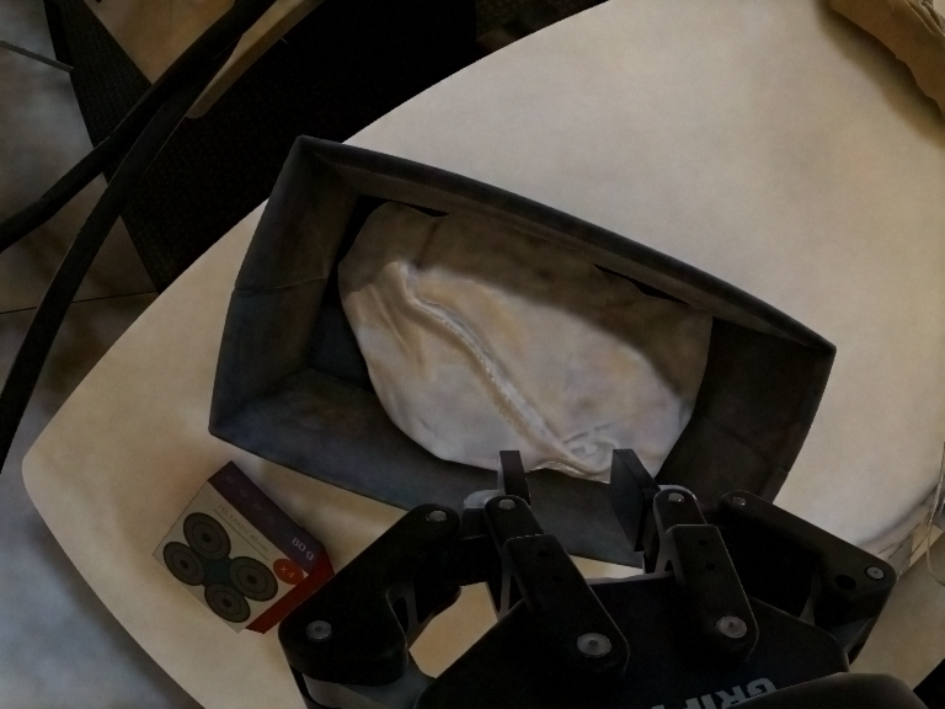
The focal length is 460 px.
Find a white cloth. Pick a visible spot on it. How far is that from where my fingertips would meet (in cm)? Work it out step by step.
Where the fingertips would meet: pixel (564, 473), depth ≈ 16.4 cm
White cloth: pixel (450, 358), depth ≈ 26.2 cm
Forward = object depth - fingertip depth = 26.2 - 16.4 = 9.8 cm
Right of the fingertips ≈ -4.7 cm
Down from the fingertips ≈ -4.2 cm
Straight-line distance = √(forward² + right² + down²) = √(9.8² + (-4.7)² + (-4.2)²) = 11.7 cm
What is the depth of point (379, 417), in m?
0.286
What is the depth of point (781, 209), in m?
0.294
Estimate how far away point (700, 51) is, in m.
0.273
